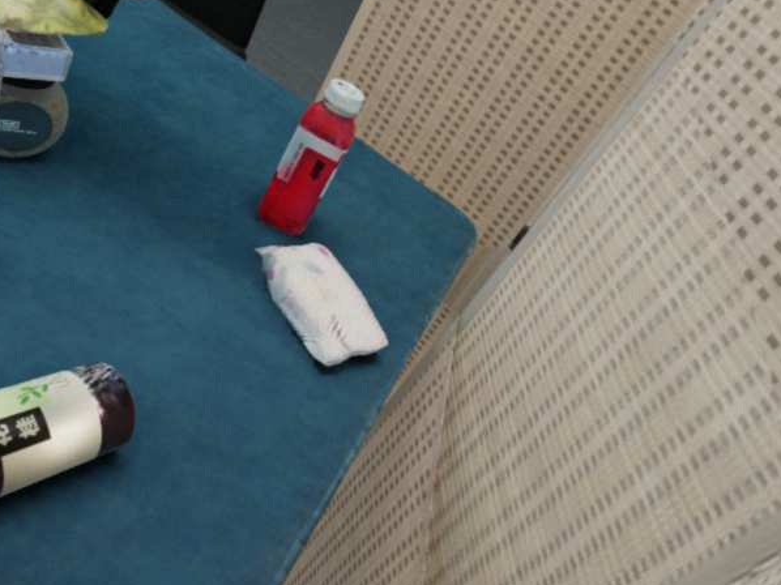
To grasp the red juice bottle near 301,163, the gripper must open about 5.9 centimeters.
